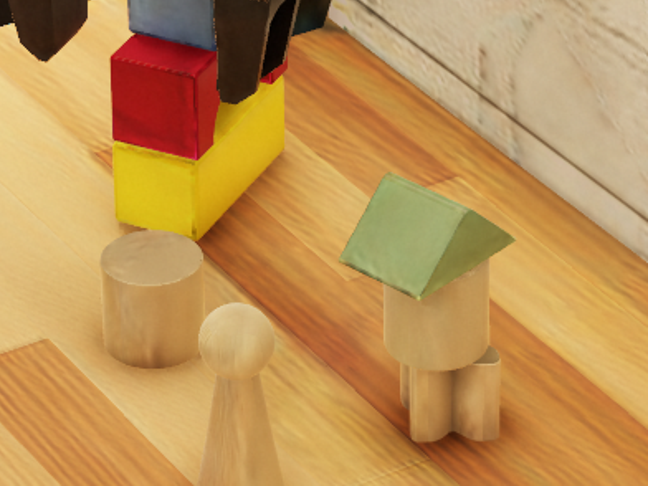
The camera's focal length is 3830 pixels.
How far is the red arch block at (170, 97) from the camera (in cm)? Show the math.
Physical size ≈ 3.3 cm
Edge pixels: (110, 84), (217, 108)
Size in the image = √((217 - 110)² + (108 - 84)²) = 110 px
Depth = focal length × physical size / size in the image = 3830 × 3.3 / 110 = 114.9 cm
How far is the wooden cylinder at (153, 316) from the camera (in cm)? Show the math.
Physical size ≈ 4.0 cm
Edge pixels: (149, 230), (156, 368)
Size in the image = √((156 - 149)² + (368 - 230)²) = 138 px
Depth = focal length × physical size / size in the image = 3830 × 4.0 / 138 = 111.0 cm
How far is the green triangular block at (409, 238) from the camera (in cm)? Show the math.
Physical size ≈ 3.3 cm
Edge pixels: (363, 215), (472, 269)
Size in the image = √((472 - 363)² + (269 - 215)²) = 122 px
Depth = focal length × physical size / size in the image = 3830 × 3.3 / 122 = 103.6 cm
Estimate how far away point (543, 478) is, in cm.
103.4
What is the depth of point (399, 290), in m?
1.015
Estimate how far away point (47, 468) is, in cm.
104.6
